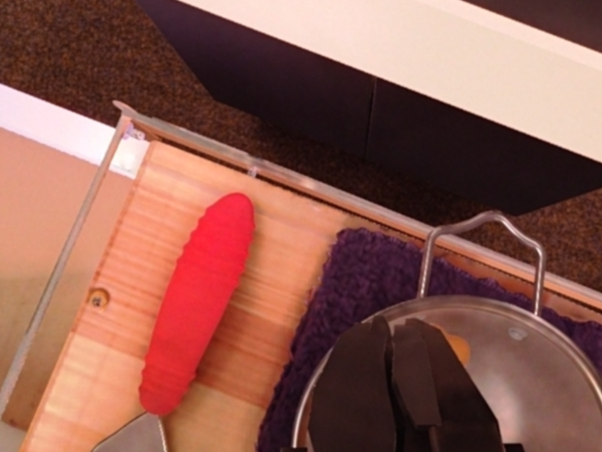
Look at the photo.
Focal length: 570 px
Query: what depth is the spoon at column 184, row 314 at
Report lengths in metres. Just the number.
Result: 0.199
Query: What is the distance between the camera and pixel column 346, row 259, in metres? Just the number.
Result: 0.199
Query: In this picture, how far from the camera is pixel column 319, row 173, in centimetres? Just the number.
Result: 74.9
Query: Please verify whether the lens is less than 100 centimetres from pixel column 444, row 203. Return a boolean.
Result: True
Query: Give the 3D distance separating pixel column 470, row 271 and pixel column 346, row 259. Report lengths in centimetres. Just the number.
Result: 4.7
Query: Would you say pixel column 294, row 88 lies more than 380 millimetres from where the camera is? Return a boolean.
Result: True
